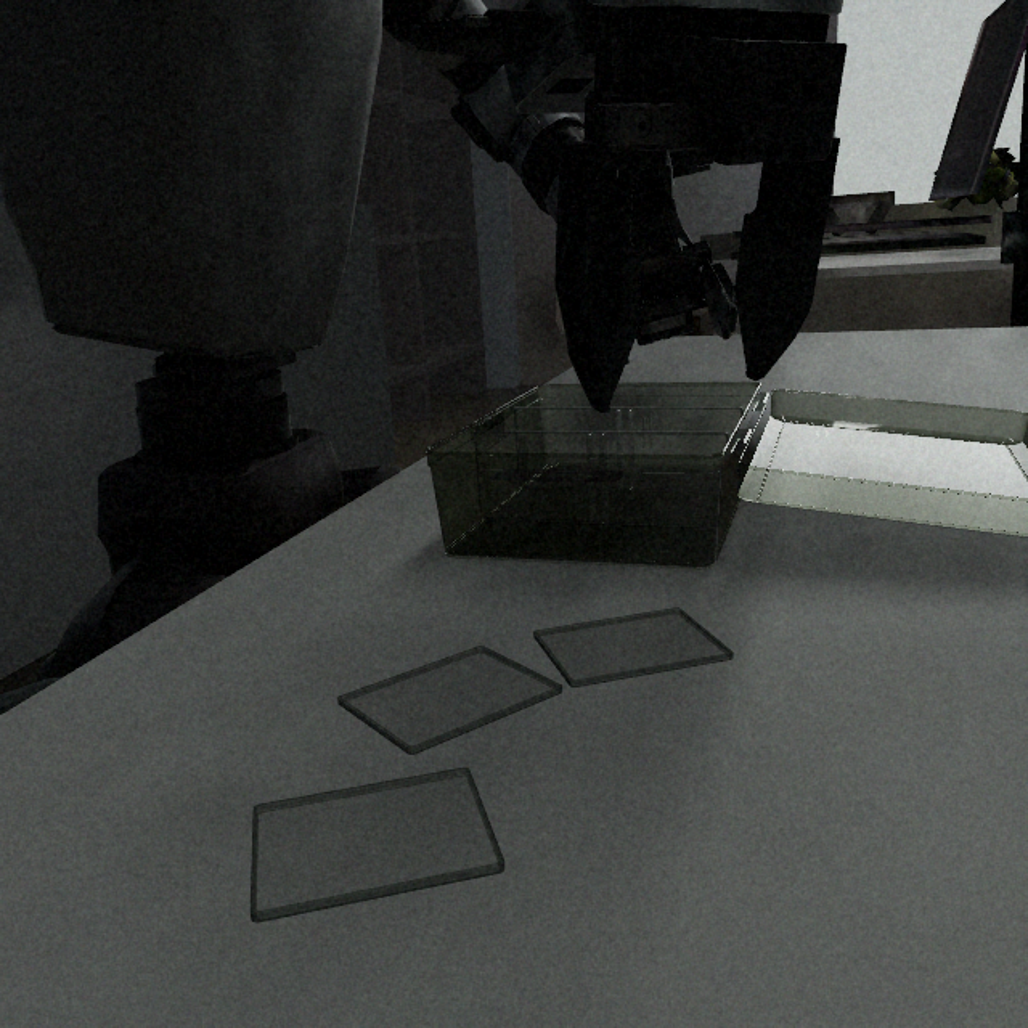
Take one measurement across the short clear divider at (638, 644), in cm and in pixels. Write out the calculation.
Physical span ≈ 5.3 cm
Edge pixels: (549, 659), (711, 633)
Apparent span = √((711 − 549)² + (659 − 633)²) = 164 px
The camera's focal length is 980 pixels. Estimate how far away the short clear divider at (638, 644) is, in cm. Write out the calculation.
Depth = focal length × physical span / apparent span = 980 × 5.3 / 164 = 31.7 cm
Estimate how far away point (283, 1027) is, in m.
0.16
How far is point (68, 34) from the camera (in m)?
0.44
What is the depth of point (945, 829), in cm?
20.5
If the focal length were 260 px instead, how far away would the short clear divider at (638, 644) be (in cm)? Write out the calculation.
Depth = focal length × physical span / apparent span = 260 × 5.3 / 164 = 8.4 cm
